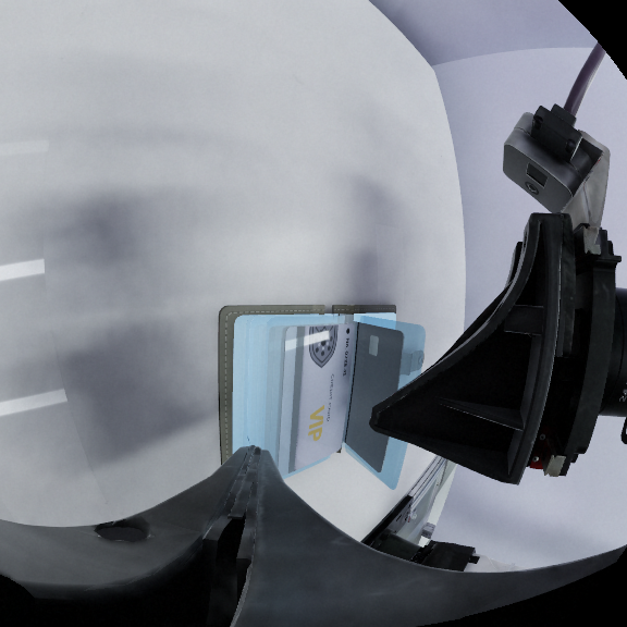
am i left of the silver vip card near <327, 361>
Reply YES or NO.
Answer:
YES
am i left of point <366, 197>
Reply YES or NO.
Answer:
YES
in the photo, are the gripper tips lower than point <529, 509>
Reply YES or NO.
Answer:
NO
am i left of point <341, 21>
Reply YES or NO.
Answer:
YES
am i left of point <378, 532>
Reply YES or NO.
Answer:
YES
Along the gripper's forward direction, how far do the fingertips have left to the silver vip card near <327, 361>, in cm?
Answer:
6.0 cm
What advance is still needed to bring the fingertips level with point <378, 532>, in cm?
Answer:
5.3 cm
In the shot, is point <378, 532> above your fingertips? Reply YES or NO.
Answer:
NO
